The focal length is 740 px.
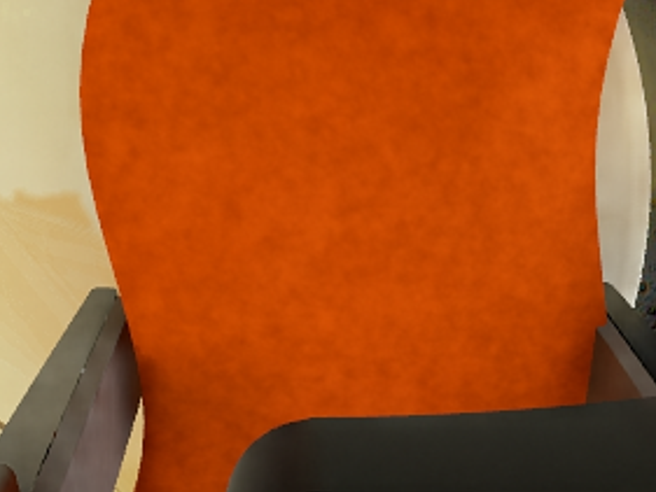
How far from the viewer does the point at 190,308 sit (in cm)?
10.2

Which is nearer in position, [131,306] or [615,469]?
[615,469]

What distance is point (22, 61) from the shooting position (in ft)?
0.51

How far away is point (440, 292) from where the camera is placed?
0.10 meters

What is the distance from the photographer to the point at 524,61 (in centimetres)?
9.5

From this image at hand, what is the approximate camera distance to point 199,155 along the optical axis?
0.314 feet

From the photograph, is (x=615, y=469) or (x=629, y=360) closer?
(x=615, y=469)

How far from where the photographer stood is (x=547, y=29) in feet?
0.31

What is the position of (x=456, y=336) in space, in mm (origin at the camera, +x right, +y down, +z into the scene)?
(18, 13, 105)

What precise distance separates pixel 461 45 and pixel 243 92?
0.03 metres

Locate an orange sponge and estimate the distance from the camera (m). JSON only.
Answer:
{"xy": [330, 101], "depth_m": 0.095}

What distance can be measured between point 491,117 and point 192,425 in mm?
61

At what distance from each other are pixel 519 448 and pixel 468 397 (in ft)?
0.30

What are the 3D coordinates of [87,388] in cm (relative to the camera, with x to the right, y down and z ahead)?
(-3.1, 1.9, 9.1)

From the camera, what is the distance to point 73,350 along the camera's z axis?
0.320 ft

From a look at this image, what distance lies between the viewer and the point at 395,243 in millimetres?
101

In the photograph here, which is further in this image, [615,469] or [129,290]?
[129,290]
